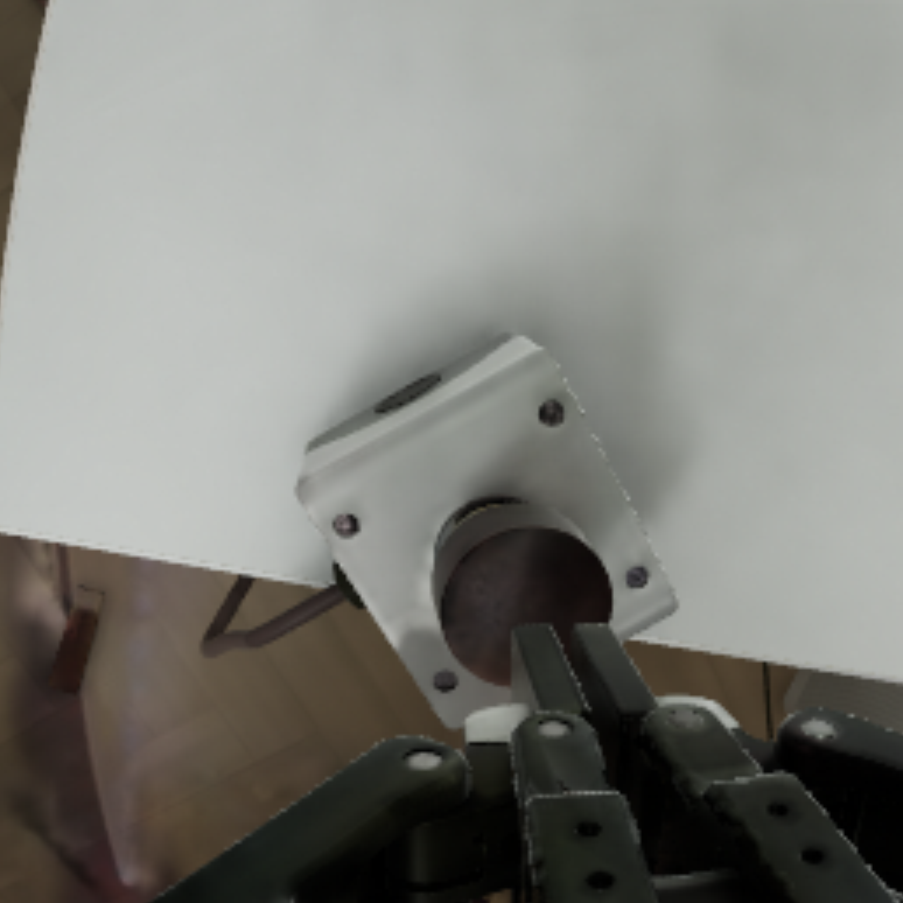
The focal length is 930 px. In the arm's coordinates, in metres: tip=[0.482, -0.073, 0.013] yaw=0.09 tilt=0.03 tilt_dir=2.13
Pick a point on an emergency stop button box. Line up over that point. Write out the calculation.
Emergency stop button box: at (519, 523)
Spot straight below the gripper: (541, 631)
Offset right in the picture ≈ -0.003 m
Offset up in the picture ≈ 0.021 m
Picture right, in the arm's axes = (cos(yaw), sin(yaw)) = (cos(0.09), sin(0.09)) = (0.996, 0.090)
Picture up, in the arm's axes = (-sin(yaw), cos(yaw)) = (-0.090, 0.996)
Move = offset right × picture right + offset up × picture up = -0.003 × (0.996, 0.090) + 0.021 × (-0.090, 0.996) = (-0.005, 0.021) m
Target = tip + move = (0.482, -0.073) + (-0.005, 0.021) = (0.477, -0.052) m
Length of the move = √((-0.005)² + 0.021²) = 0.022 m
Lined up before the move (within 0.02 m)? 0.022 ≥ 0.02, so no
